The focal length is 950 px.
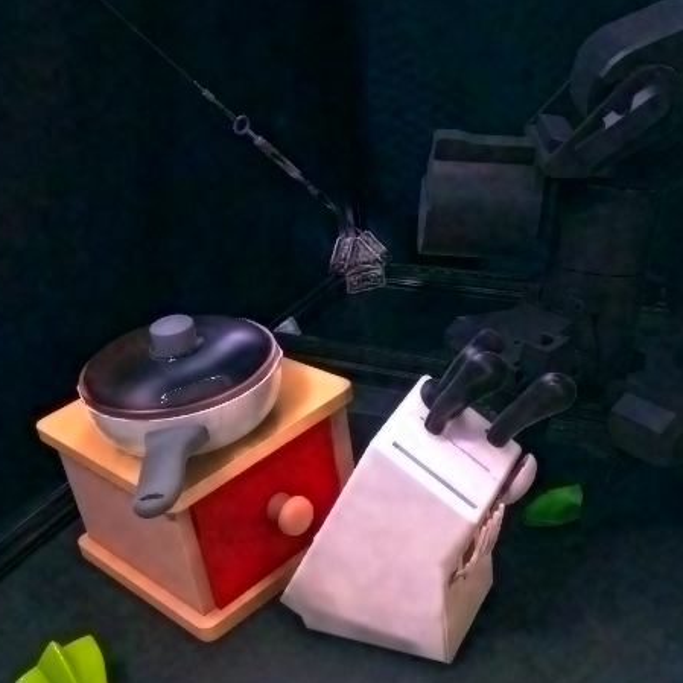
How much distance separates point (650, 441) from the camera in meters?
0.502

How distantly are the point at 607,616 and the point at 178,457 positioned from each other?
26.0 cm

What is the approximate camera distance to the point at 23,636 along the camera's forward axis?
576 mm

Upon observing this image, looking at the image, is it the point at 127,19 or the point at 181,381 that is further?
the point at 127,19

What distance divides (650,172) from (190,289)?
405 millimetres

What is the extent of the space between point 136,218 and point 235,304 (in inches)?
5.92

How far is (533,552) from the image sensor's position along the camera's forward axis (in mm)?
591

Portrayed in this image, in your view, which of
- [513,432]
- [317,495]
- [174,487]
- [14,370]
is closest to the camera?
[174,487]

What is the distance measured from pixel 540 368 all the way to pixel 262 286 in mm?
433

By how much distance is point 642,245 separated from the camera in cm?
53.3

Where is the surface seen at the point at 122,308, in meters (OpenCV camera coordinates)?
(-0.171, -0.026, 0.736)

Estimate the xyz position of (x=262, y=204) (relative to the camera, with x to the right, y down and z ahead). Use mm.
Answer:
(-73, -123, 875)

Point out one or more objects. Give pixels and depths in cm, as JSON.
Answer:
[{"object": "toy kitchen knife", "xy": [478, 371], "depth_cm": 45.1}, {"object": "toy knife block", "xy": [361, 546], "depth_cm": 49.6}, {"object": "toy lid", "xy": [123, 379], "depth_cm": 53.0}]

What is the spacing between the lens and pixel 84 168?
686mm

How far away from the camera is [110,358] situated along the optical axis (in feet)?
1.831

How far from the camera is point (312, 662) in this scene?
1.735 ft

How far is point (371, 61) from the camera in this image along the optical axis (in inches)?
35.71

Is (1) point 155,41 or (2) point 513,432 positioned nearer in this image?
(2) point 513,432
